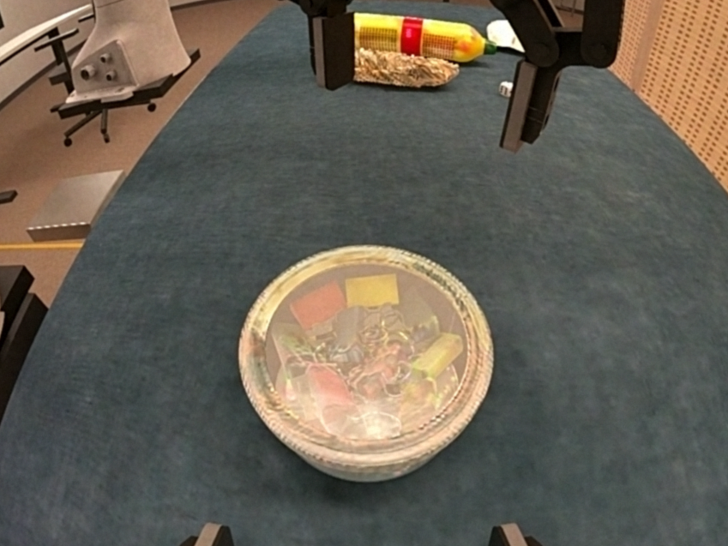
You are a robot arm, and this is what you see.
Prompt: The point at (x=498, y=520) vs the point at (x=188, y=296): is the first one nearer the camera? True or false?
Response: true

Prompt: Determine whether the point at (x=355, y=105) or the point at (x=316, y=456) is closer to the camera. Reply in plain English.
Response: Between the point at (x=355, y=105) and the point at (x=316, y=456), the lens is nearest to the point at (x=316, y=456).

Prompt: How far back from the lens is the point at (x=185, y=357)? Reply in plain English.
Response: Looking through the camera, the point at (x=185, y=357) is about 212 mm away.

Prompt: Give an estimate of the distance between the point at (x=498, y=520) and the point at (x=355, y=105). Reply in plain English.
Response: In the real scene, the point at (x=498, y=520) and the point at (x=355, y=105) are separated by 406 mm, point to point.

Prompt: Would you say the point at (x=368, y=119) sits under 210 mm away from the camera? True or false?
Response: false

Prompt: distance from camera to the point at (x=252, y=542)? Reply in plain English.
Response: The depth at the point at (x=252, y=542) is 148 mm.

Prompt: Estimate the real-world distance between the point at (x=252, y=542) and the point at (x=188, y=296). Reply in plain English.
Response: The estimated distance from the point at (x=188, y=296) to the point at (x=252, y=542) is 158 mm.

